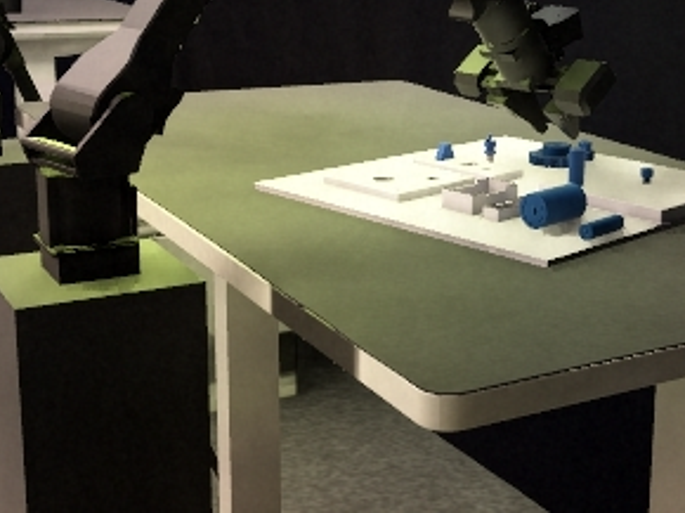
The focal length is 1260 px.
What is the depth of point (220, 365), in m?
1.879
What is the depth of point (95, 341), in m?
0.930
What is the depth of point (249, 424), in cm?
189.1
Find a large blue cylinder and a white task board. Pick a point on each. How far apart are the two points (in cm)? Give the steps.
Large blue cylinder: pixel (549, 204), depth ≈ 110.9 cm
White task board: pixel (428, 192), depth ≈ 122.9 cm
Gap across the image ≈ 11.7 cm
Depth gap = 122.9 - 110.9 = 12.0 cm
Straight-line distance = √(gap across the image² + depth gap²) = √(11.7² + 12.0²) = 16.8 cm
